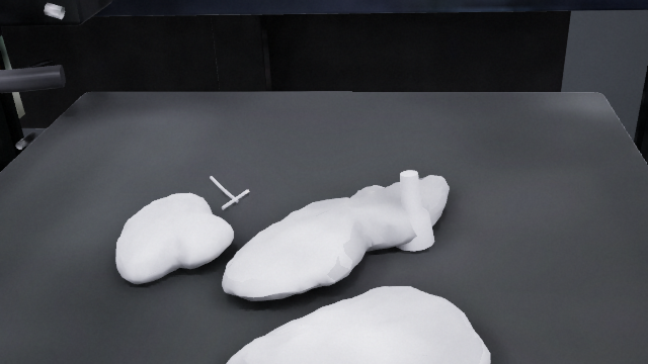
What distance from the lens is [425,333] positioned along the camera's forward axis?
6.19 inches

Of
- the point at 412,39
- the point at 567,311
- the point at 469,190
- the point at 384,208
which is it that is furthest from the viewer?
the point at 412,39

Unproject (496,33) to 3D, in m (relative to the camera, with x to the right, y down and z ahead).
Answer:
(0.154, -0.132, 0.634)

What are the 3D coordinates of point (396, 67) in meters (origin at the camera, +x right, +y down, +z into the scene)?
(0.067, -0.107, 0.659)

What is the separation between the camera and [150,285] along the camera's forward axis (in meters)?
0.20

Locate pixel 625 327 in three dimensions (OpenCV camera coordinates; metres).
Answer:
(0.075, 0.036, 0.176)

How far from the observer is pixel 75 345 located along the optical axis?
17.8cm

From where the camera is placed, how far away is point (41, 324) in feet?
0.61

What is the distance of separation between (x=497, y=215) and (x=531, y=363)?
66 mm

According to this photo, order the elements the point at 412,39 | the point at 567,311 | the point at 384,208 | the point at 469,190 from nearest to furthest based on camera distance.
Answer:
the point at 567,311, the point at 384,208, the point at 469,190, the point at 412,39

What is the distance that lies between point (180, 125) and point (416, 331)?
0.17 metres

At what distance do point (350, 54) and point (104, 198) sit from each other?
444 millimetres

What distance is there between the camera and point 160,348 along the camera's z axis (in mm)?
176

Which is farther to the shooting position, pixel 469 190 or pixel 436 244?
pixel 469 190

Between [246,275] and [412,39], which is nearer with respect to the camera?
[246,275]

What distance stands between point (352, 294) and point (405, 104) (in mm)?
133

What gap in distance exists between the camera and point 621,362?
165mm

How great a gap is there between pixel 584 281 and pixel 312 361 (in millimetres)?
82

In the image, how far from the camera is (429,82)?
66.2 centimetres

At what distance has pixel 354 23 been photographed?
64.3 cm

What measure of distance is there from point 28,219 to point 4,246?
0.01 metres

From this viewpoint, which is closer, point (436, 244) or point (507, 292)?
point (507, 292)

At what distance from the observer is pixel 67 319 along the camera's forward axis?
0.615 feet
